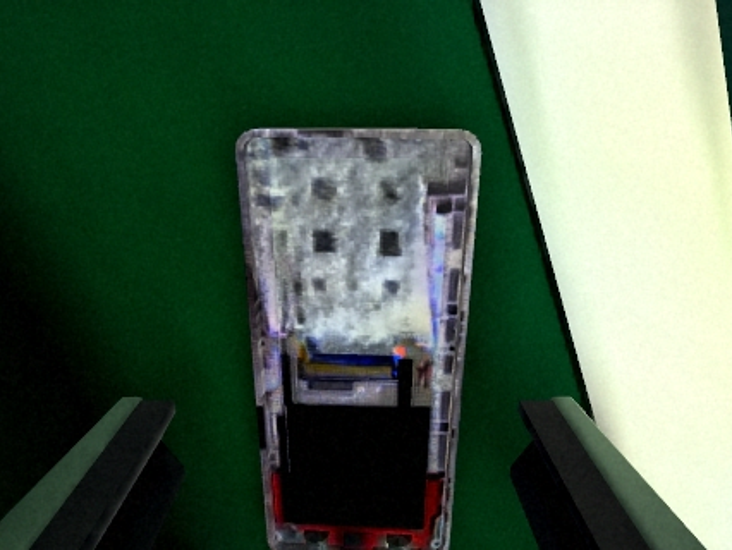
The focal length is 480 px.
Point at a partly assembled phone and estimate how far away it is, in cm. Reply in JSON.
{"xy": [354, 207], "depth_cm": 11.9}
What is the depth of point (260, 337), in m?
0.131
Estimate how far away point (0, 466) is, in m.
0.163
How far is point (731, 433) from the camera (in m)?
0.137
